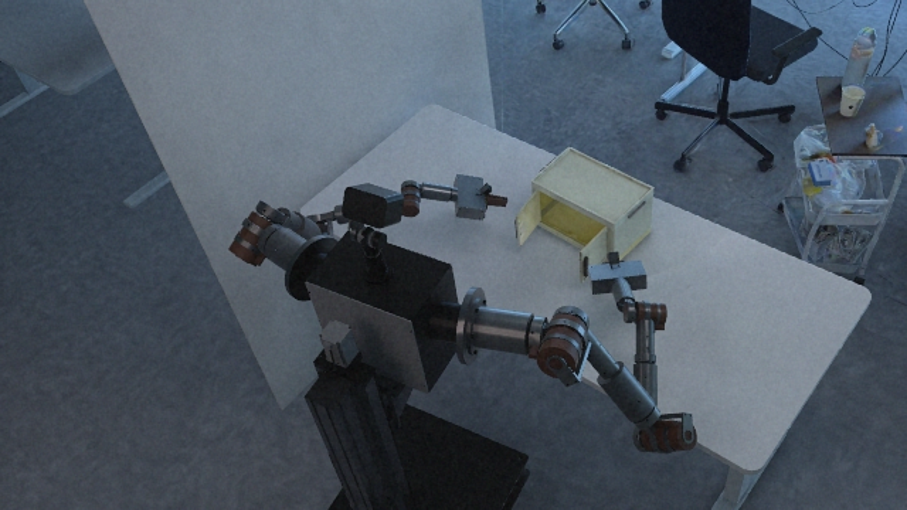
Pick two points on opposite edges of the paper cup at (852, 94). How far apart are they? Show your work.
Real span ≈ 11.7 cm
Endpoints: (842, 114), (858, 83)
Apparent span = sqrt((858 - 842)^2 + (114 - 83)^2) = 35 px
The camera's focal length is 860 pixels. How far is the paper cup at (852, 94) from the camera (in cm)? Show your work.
Depth = focal length * real span / apparent span = 860 * 11.7 / 35 = 287.5 cm
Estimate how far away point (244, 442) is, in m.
3.240
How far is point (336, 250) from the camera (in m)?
2.006
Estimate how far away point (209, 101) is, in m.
2.438
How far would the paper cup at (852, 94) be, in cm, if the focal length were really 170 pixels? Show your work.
Depth = focal length * real span / apparent span = 170 * 11.7 / 35 = 56.8 cm
